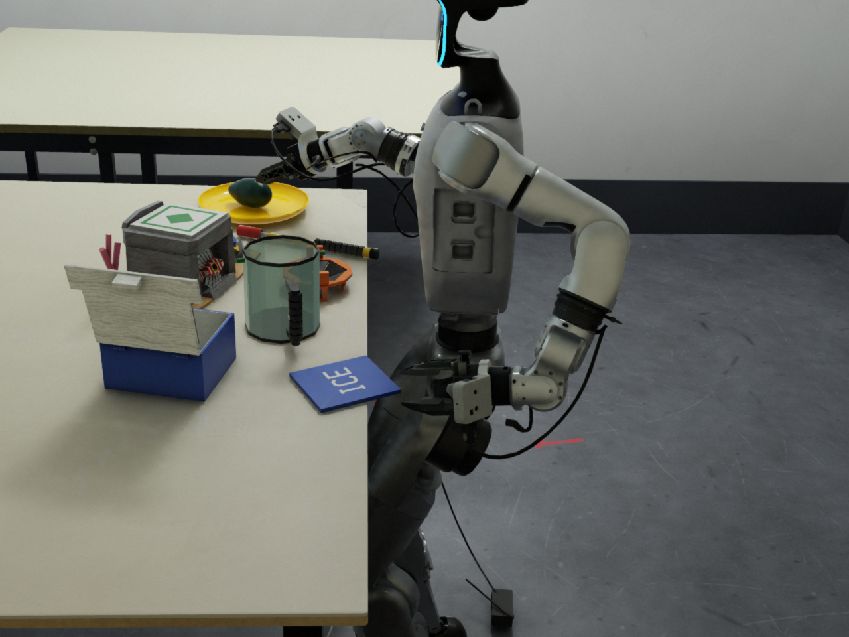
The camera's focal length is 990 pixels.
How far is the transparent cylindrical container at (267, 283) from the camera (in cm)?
147.1
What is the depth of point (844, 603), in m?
2.122
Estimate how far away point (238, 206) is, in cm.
183.5
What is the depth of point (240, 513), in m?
1.040
